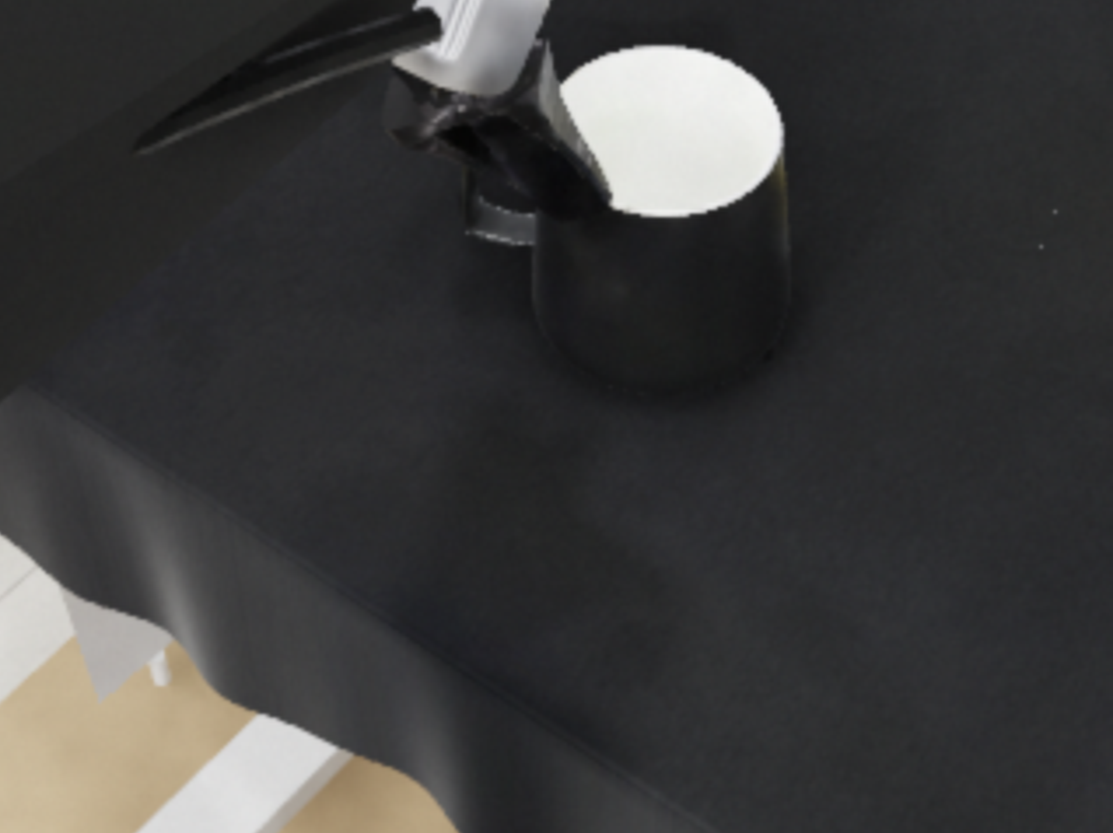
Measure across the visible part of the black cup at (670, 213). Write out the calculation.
Physical size: about 10.9 cm
Edges: (535, 313), (780, 133)
Size in the image = sqrt((780 - 535)^2 + (313 - 133)^2) = 304 px
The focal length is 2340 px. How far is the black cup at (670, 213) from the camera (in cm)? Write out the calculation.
Distance from the camera = focal length * physical size / size in the image = 2340 * 10.9 / 304 = 83.9 cm
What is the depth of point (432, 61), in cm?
38.3
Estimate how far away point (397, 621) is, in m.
0.783
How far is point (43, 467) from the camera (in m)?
0.868
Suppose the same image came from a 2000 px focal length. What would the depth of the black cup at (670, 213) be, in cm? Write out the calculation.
Distance from the camera = focal length * physical size / size in the image = 2000 * 10.9 / 304 = 71.7 cm
